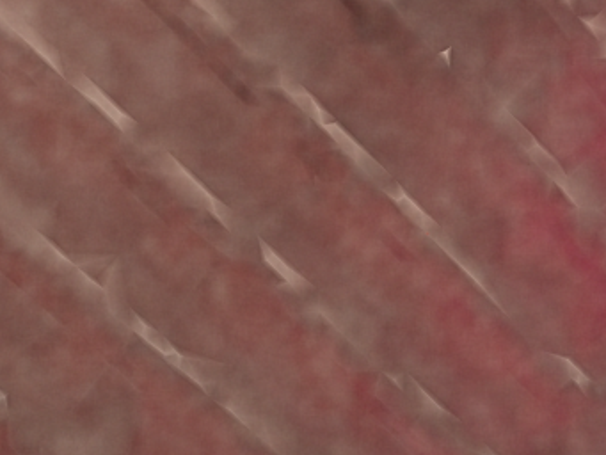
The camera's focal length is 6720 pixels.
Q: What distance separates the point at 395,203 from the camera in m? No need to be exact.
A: 1.7 meters.
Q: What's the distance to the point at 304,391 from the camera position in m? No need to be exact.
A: 1.6 meters.
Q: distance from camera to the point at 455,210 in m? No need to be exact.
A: 1.7 meters.
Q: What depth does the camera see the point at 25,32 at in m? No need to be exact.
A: 1.7 meters.
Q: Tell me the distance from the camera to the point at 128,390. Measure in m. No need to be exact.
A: 1.6 meters.
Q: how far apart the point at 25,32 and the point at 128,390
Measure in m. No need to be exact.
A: 0.1 meters.
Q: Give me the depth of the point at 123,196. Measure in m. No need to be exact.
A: 1.7 meters.
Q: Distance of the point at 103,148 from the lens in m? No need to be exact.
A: 1.7 meters.
